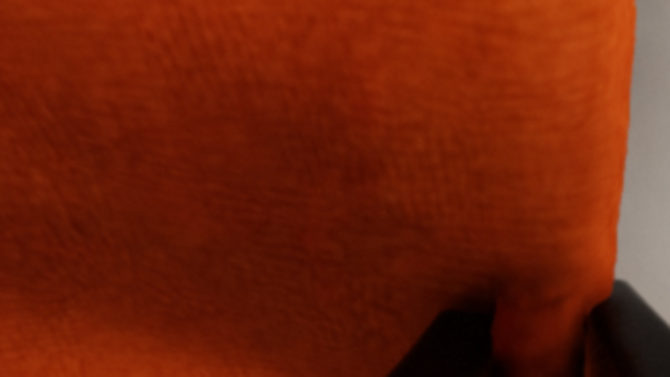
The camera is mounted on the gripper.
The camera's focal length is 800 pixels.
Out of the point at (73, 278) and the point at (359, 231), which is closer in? the point at (359, 231)
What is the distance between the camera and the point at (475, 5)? 5.9 cm
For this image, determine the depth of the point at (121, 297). 10.4 cm
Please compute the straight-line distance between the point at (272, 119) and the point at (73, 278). 3.9 cm
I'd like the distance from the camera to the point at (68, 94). 8.2 cm
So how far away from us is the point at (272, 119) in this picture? 7.7 cm
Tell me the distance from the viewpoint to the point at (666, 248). 10.9 cm
